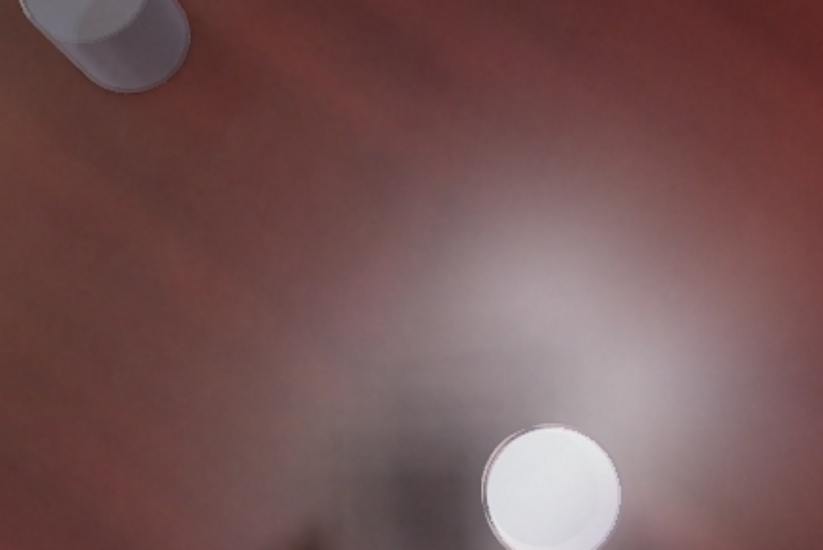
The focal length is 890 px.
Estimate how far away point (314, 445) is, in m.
0.18
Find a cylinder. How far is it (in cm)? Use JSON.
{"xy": [554, 481], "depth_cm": 15.8}
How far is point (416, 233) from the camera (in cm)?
18.8
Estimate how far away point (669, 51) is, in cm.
19.6
